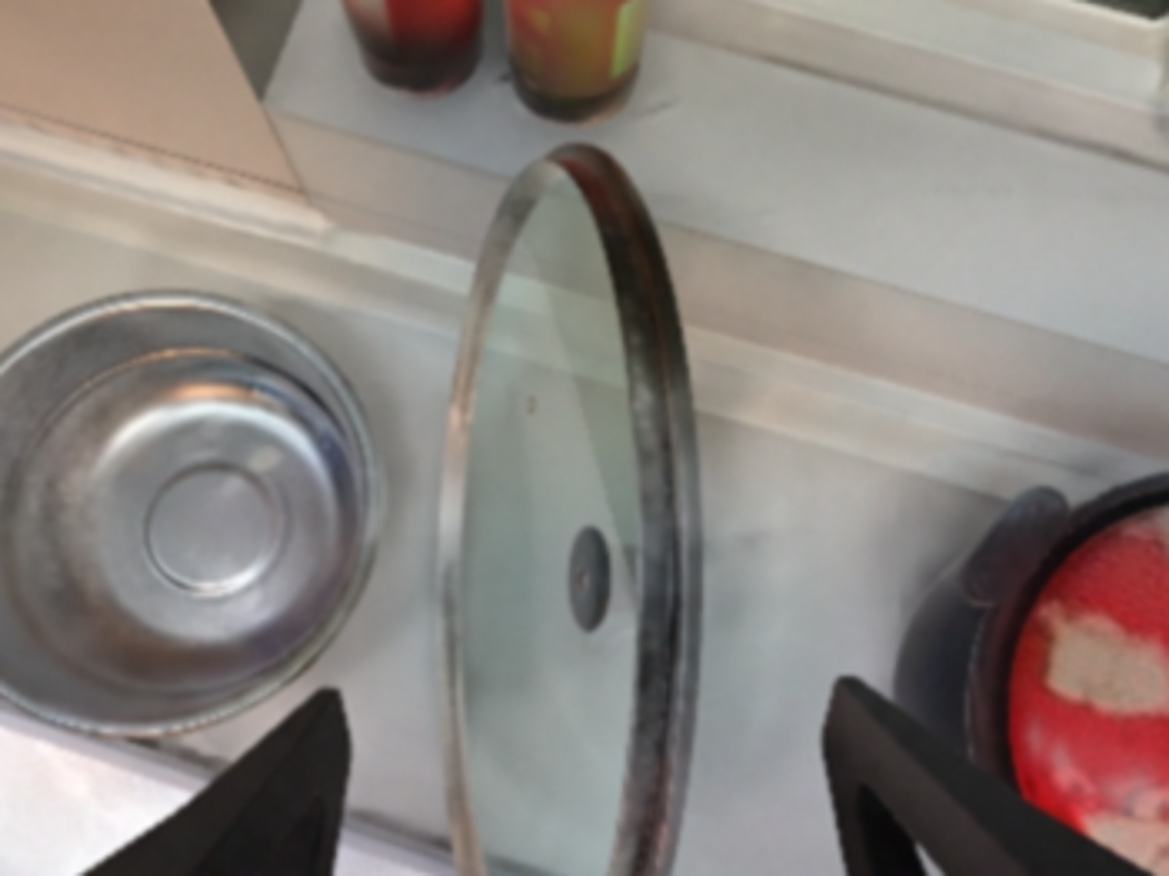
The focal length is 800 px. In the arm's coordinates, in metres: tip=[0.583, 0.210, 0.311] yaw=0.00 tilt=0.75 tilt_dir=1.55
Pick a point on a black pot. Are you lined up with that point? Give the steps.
Black pot: at (947, 697)
Going straight down, the gripper lands at: (554, 683)
Error right in the picture ≈ 0.188 m
Error up in the picture ≈ -0.006 m
Picture right, in the arm's axes = (cos(yaw), sin(yaw)) = (cos(0.00), sin(0.00)) = (1.000, 0.000)
Picture up, in the arm's axes = (-sin(yaw), cos(yaw)) = (0.000, 1.000)
Move = error right × picture right + error up × picture up = 0.188 × (1.000, 0.000) + (-0.006) × (0.000, 1.000) = (0.188, -0.006) m
Goal = tip + move = (0.583, 0.210) + (0.188, -0.006) = (0.771, 0.204) m
Distance to move = √(0.188² + (-0.006)²) = 0.188 m
Lined up (within 0.02 m)? 0.188 ≥ 0.02, so no
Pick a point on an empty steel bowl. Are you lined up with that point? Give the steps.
Empty steel bowl: at (68, 574)
Going straight down, the gripper lands at: (554, 683)
Error right in the picture ≈ -0.277 m
Error up in the picture ≈ 0.058 m
Picture right, in the arm's axes = (cos(yaw), sin(yaw)) = (cos(0.00), sin(0.00)) = (1.000, 0.000)
Picture up, in the arm's axes = (-sin(yaw), cos(yaw)) = (0.000, 1.000)
Move = error right × picture right + error up × picture up = -0.277 × (1.000, 0.000) + 0.058 × (0.000, 1.000) = (-0.277, 0.058) m
Goal = tip + move = (0.583, 0.210) + (-0.277, 0.058) = (0.306, 0.268) m
Distance to move = √((-0.277)² + 0.058²) = 0.283 m
Lined up (within 0.02 m)? 0.283 ≥ 0.02, so no
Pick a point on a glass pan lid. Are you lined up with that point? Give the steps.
Glass pan lid: at (561, 304)
Going straight down, the gripper lands at: (554, 683)
Error right in the picture ≈ 0.000 m
Error up in the picture ≈ 0.154 m
Picture right, in the arm's axes = (cos(yaw), sin(yaw)) = (cos(0.00), sin(0.00)) = (1.000, 0.000)
Picture up, in the arm's axes = (-sin(yaw), cos(yaw)) = (0.000, 1.000)
Move = error right × picture right + error up × picture up = 0.000 × (1.000, 0.000) + 0.154 × (0.000, 1.000) = (0.000, 0.154) m
Goal = tip + move = (0.583, 0.210) + (0.000, 0.154) = (0.583, 0.364) m
Distance to move = √(0.000² + 0.154²) = 0.154 m
Lined up (within 0.02 m)? 0.154 ≥ 0.02, so no
